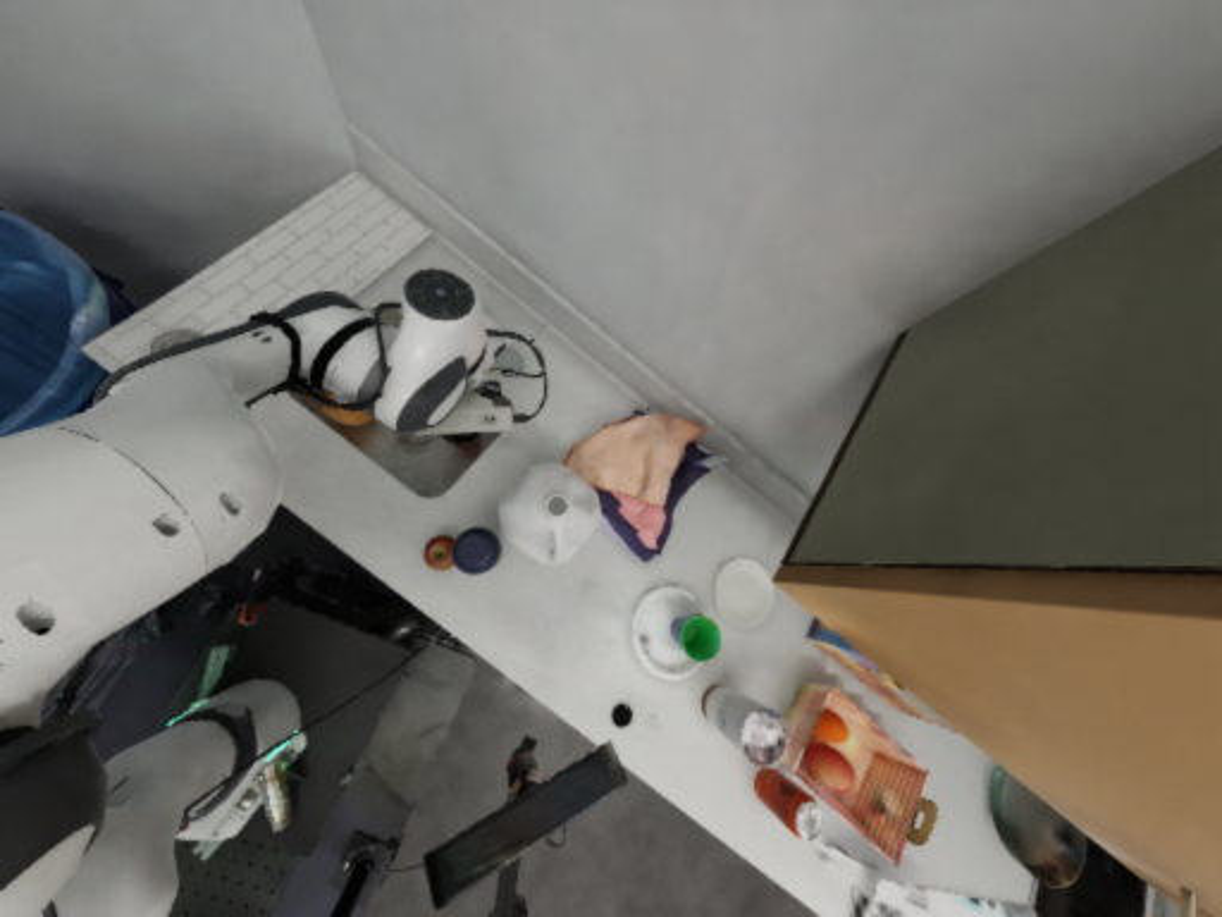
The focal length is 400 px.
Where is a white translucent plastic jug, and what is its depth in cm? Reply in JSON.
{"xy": [557, 524], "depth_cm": 58.6}
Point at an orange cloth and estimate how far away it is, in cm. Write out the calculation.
Position in the image: (647, 445)
Endpoints: (619, 491), (645, 415)
Size in pixels = √((645 - 619)² + (491 - 415)²) = 80 px
True size ≈ 17.1 cm
Depth = focal length × true size / size in pixels = 400 × 17.1 / 80 = 85.5 cm
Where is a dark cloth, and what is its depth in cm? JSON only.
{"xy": [693, 462], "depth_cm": 82.5}
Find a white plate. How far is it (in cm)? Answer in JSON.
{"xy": [681, 602], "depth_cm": 83.3}
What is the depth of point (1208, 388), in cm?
17.3
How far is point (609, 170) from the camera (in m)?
0.535
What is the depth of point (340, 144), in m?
0.848
